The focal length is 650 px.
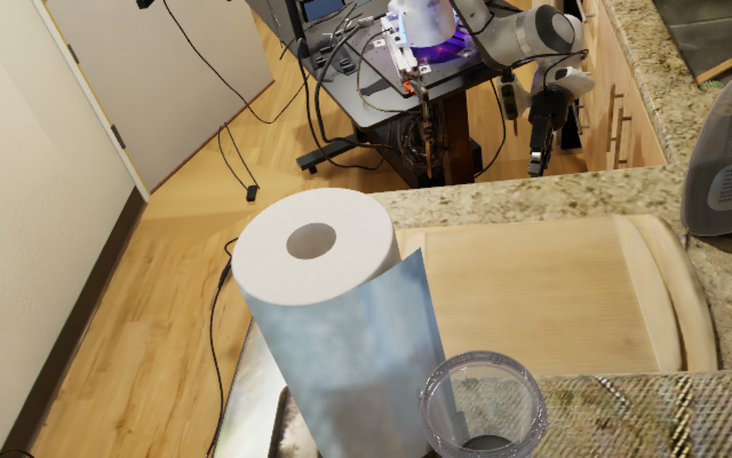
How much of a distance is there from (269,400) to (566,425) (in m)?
0.611

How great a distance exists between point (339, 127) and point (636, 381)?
2306 mm

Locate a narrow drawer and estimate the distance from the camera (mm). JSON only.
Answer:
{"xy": [587, 126], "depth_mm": 2121}

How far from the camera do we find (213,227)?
2550 mm

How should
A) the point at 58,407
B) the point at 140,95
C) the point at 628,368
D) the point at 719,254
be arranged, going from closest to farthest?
the point at 628,368 < the point at 719,254 < the point at 58,407 < the point at 140,95

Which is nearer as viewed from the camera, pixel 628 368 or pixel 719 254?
pixel 628 368

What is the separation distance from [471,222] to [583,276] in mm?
225

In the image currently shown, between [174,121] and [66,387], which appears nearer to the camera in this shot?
[66,387]

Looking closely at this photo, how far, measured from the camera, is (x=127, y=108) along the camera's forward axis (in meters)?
2.584

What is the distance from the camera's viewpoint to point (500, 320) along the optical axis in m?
0.885

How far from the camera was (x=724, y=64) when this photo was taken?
4.897 ft

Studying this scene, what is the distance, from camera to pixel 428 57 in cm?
168.9

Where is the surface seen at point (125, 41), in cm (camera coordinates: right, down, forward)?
(-92.5, -71.8, 250.2)

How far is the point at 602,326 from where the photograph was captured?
0.846m

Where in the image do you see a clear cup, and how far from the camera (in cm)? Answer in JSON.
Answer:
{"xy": [478, 397], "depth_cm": 61.3}

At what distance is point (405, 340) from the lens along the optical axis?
21.70 inches

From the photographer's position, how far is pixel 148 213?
2.695 m

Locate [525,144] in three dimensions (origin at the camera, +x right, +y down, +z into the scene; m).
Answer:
(0.624, -0.329, 2.546)

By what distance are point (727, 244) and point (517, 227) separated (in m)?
0.299
